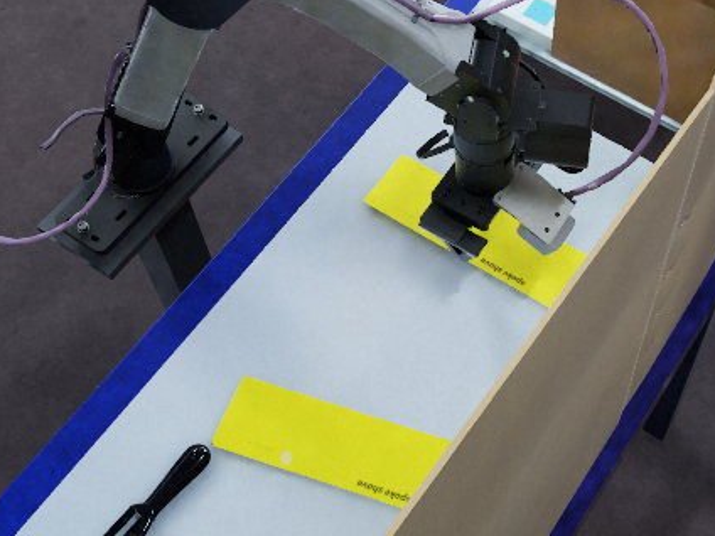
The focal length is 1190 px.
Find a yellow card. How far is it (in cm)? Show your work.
Pixel: (344, 464)
Edge pixels: (318, 480), (342, 406)
Apparent size = √((342 − 318)² + (480 − 406)²) = 78 px
Real size ≈ 7.5 cm
Distance from the camera = focal length × real size ÷ apparent size = 1190 × 7.5 ÷ 78 = 114.4 cm
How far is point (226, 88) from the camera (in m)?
2.282
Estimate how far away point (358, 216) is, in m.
1.275
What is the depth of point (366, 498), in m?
1.106
